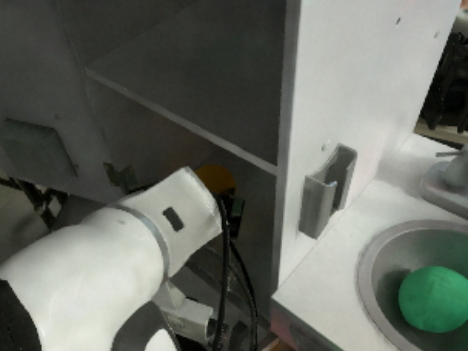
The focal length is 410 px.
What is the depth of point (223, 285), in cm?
29.3
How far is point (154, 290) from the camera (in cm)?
33.2
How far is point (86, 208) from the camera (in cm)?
66.1
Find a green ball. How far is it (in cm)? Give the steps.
Location: (430, 291)
Opposite edges: (436, 266), (436, 332)
Size in the image = 332 - 266 = 66 px
Real size ~ 6.3 cm
Distance = focal length * real size / size in the image = 410 * 6.3 / 66 = 39.1 cm
